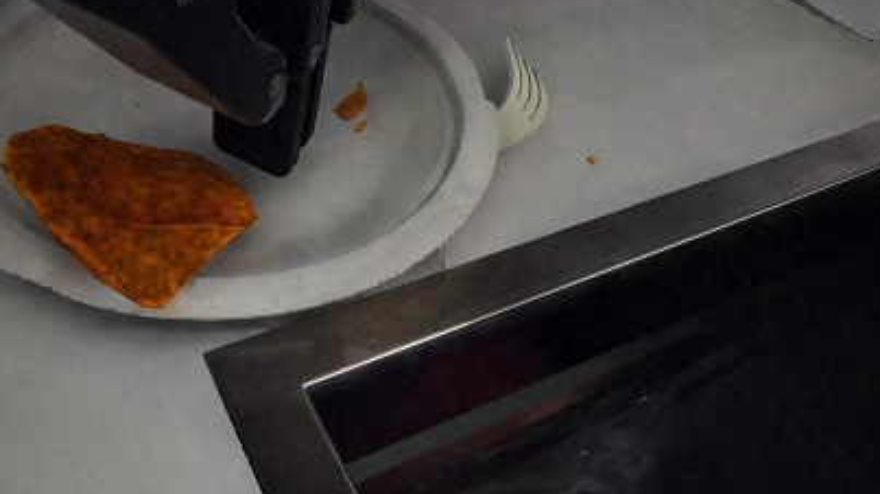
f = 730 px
deeper object, the beige fork at column 525, row 92 vs the orange corn chip at column 162, row 224: The beige fork.
the orange corn chip at column 162, row 224 width: 4.2 centimeters.
